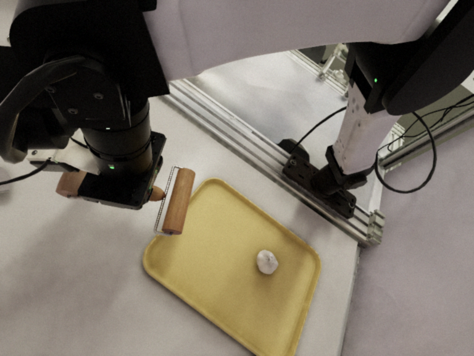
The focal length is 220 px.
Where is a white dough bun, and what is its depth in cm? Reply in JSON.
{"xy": [266, 258], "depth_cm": 41.3}
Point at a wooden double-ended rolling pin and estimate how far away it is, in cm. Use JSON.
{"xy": [176, 209], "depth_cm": 32.9}
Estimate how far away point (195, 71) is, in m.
0.14
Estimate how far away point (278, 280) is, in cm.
42.8
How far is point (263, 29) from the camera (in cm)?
13.2
